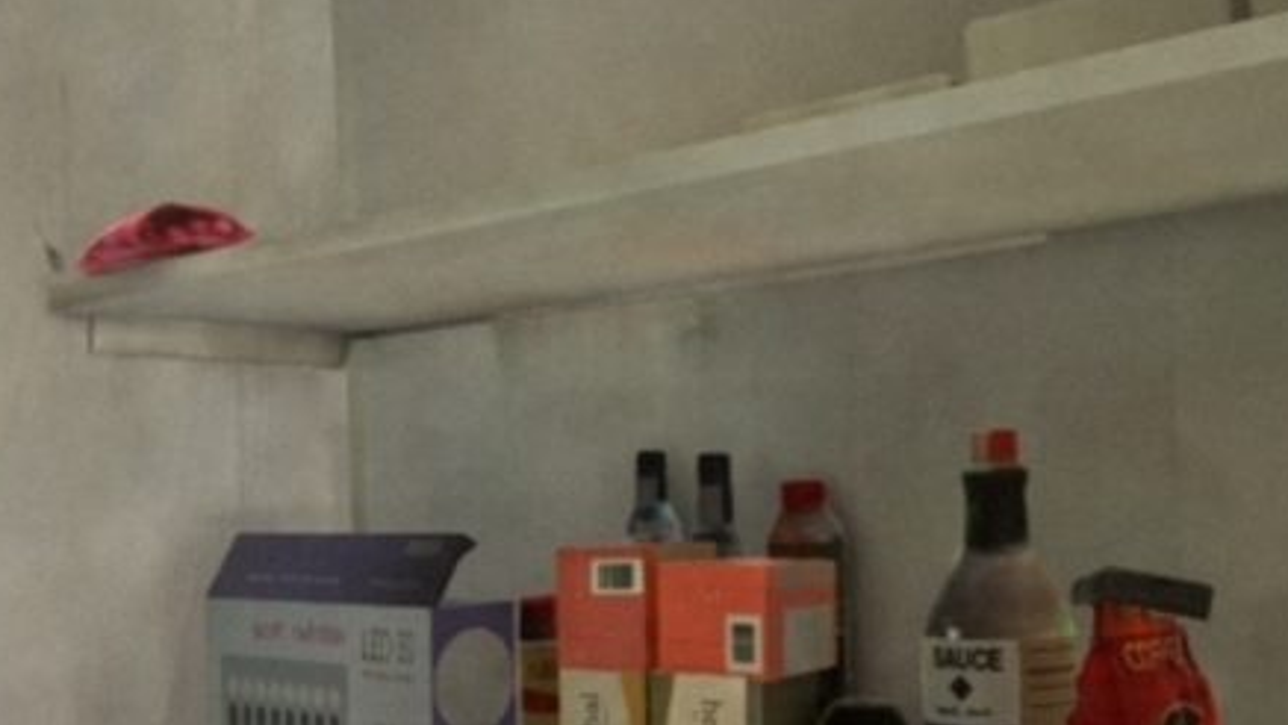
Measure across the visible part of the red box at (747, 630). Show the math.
True size ≈ 7.1 cm
Endpoints: (747, 559), (747, 674)
Size in the image = 674 - 559 = 115 px
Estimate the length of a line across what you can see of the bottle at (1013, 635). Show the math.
True size ≈ 8.5 cm
Endpoints: (922, 635), (1075, 635)
Size in the image = 1075 - 922 = 153 px
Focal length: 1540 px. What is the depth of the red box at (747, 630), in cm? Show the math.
Depth = focal length * true size / size in the image = 1540 * 7.1 / 115 = 95.1 cm
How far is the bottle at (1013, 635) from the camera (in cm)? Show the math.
Depth = focal length * true size / size in the image = 1540 * 8.5 / 153 = 85.6 cm
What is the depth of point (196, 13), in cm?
136.5
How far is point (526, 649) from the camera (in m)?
1.184
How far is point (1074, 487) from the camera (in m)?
1.021
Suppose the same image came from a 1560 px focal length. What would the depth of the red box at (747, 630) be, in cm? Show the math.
Depth = focal length * true size / size in the image = 1560 * 7.1 / 115 = 96.3 cm
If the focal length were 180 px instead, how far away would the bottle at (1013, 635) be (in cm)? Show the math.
Depth = focal length * true size / size in the image = 180 * 8.5 / 153 = 10.0 cm
